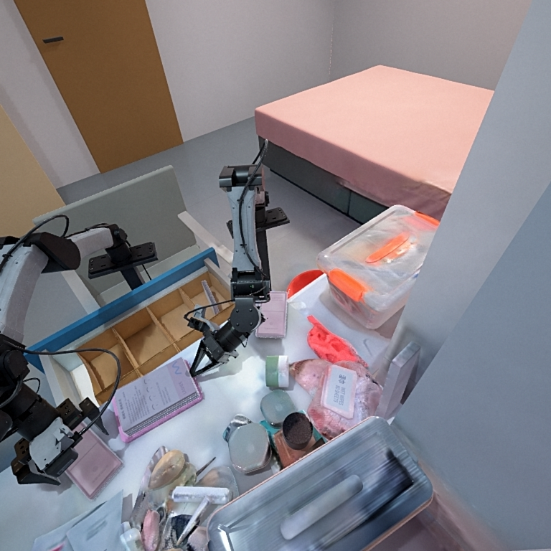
Of the drawer located at x=97, y=326 and the white bottle located at x=133, y=543, the camera is closer to the white bottle.
For the false eyelash pack located at x=160, y=399 versus the spot at x=210, y=497, closer to the camera is the spot at x=210, y=497.
From where the picture was taken, the spot at x=356, y=524 is about 15 in away.
